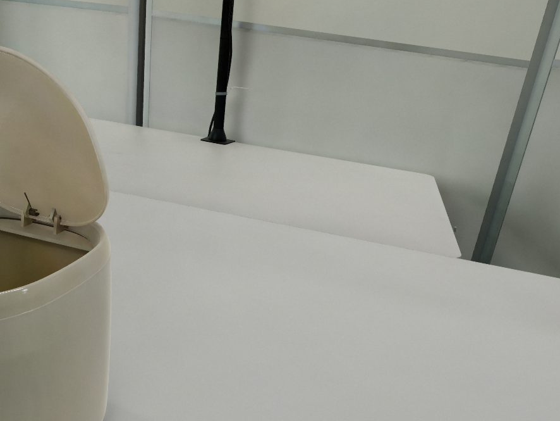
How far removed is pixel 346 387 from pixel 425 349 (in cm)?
11.1

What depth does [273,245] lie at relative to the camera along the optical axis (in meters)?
0.661

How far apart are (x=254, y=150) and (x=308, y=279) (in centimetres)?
74.8

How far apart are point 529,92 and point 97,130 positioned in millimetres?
1114

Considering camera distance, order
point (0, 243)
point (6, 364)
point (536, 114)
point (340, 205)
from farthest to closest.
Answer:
1. point (536, 114)
2. point (340, 205)
3. point (0, 243)
4. point (6, 364)

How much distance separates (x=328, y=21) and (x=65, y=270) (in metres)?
1.180

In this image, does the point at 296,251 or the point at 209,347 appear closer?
the point at 209,347

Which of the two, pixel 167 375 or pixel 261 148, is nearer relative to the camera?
pixel 167 375

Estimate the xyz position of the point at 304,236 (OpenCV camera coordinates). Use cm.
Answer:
(3.7, 3.9, 71.1)

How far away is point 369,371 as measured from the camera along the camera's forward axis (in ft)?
1.365

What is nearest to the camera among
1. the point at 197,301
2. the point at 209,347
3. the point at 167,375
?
the point at 167,375

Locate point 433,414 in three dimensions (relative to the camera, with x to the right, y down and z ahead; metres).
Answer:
(0.121, 0.161, 0.374)

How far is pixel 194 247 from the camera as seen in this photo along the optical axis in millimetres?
621

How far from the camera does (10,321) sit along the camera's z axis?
20.6 centimetres

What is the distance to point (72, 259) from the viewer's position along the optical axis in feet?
1.055

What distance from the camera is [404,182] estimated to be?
3.743 feet

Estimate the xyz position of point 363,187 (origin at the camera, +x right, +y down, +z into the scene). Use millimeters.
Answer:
(181, -50, 1051)

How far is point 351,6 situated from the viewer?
4.097ft

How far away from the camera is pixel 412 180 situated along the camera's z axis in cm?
117.8

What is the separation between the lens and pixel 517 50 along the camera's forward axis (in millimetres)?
1213

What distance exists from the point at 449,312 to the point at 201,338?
0.936 feet

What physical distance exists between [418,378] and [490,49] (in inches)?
41.35

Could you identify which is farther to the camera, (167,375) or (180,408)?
(167,375)
